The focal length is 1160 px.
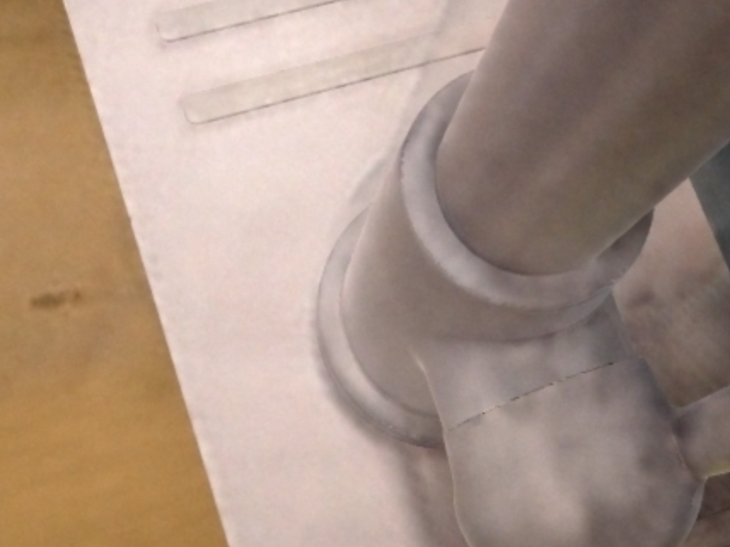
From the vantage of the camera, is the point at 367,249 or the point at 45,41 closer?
the point at 367,249

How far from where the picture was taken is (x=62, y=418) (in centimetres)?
30.6

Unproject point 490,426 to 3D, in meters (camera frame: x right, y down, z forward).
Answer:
(0.018, 0.021, 0.163)

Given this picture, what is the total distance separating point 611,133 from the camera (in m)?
0.099

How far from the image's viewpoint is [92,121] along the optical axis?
1.093 feet

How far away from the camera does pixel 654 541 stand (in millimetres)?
157

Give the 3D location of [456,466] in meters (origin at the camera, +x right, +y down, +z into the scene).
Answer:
(0.013, 0.028, 0.170)

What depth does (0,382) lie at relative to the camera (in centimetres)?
30.7

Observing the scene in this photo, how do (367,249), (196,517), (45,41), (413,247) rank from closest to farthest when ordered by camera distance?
(413,247)
(367,249)
(196,517)
(45,41)

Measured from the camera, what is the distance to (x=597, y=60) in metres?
0.090

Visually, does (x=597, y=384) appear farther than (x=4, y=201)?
No

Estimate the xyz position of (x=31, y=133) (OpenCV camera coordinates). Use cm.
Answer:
(-9.3, -3.9, 32.9)

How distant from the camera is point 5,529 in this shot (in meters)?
0.296

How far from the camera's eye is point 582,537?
0.155m

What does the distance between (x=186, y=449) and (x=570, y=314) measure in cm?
17.7

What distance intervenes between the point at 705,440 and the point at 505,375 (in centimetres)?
2.9

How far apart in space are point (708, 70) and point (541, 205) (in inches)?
1.52

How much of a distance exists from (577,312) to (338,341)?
0.222 feet

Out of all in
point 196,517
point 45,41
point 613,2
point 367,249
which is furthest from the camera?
point 45,41

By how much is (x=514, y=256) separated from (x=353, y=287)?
0.057 m

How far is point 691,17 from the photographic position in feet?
0.256

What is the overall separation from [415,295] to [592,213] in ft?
0.147

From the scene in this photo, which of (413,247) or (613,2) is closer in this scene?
(613,2)
